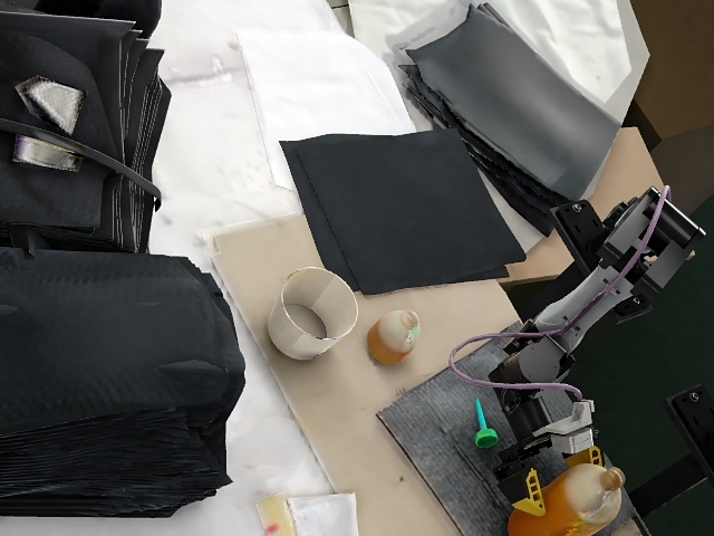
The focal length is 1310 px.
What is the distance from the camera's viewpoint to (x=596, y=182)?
8.148ft

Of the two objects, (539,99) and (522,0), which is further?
(522,0)

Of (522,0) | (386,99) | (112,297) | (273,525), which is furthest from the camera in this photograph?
(522,0)

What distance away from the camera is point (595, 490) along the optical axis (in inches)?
66.08

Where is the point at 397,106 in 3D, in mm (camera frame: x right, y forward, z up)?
(68, 2177, 267)

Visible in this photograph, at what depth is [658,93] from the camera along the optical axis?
2732mm

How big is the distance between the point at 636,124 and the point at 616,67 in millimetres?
126

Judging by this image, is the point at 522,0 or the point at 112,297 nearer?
the point at 112,297

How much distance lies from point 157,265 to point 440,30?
107.0cm

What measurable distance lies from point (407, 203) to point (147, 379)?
0.672 meters

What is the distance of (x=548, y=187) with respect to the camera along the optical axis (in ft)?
7.657

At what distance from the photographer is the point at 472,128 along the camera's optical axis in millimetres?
2329

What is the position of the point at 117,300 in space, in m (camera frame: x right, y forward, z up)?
(-0.283, 1.550, -0.039)

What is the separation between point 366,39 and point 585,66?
19.47 inches

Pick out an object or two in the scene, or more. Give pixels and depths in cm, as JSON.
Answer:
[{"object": "black fabric panel", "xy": [395, 210], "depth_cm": 204.2}, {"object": "white sheet", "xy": [299, 89], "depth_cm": 209.8}, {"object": "small cream cup", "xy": [295, 328], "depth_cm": 175.8}]

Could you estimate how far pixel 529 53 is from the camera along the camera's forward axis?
253.2 cm

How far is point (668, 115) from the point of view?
106.62 inches

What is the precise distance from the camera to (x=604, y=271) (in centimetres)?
166.9
